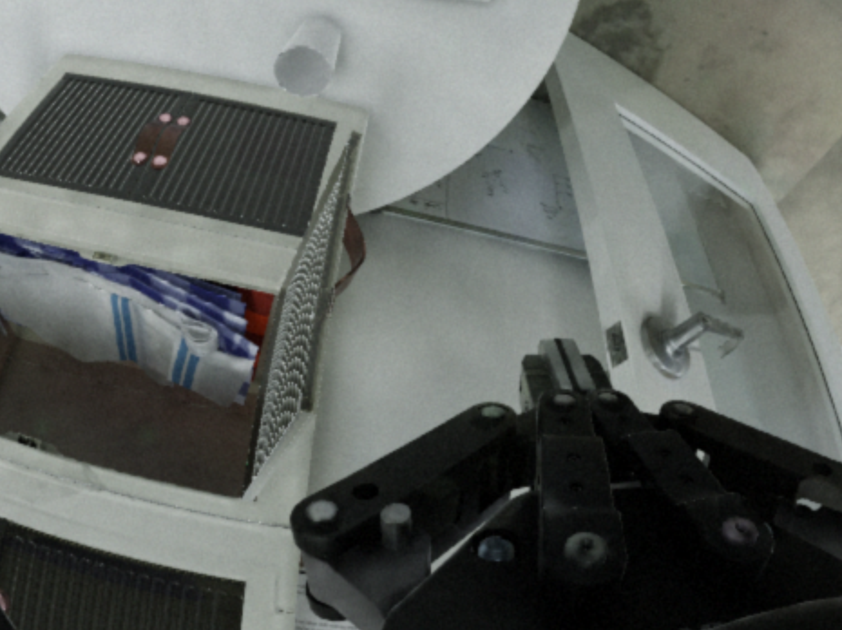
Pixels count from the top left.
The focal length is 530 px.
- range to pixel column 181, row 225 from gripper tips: 43.2 centimetres
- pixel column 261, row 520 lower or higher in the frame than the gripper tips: lower
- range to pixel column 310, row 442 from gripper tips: 29.1 centimetres
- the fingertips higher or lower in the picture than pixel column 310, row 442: higher
